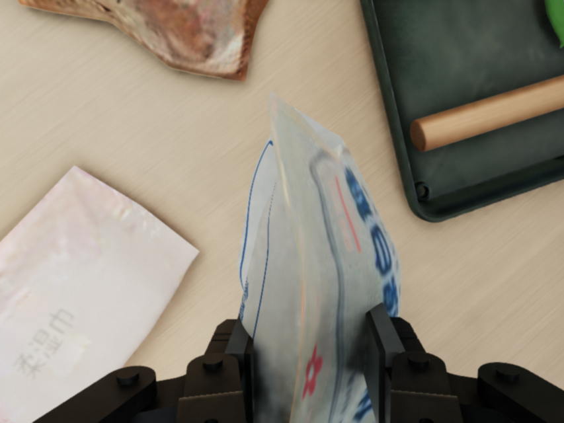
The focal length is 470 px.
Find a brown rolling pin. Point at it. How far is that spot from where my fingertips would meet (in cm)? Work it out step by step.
Where the fingertips would meet: at (312, 339), depth ~ 15.0 cm
Brown rolling pin: at (471, 124), depth ~ 32.5 cm
Ahead = object depth - fingertip depth = 32.5 - 15.0 = 17.5 cm
Right of the fingertips ~ 11.8 cm
Down from the fingertips ~ -10.1 cm
Distance = sqrt(ahead**2 + right**2 + down**2) = sqrt(17.5**2 + 11.8**2 + (-10.1)**2) = 23.4 cm
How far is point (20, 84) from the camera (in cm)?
28.6
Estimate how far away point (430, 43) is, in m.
0.333
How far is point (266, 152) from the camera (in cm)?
23.0
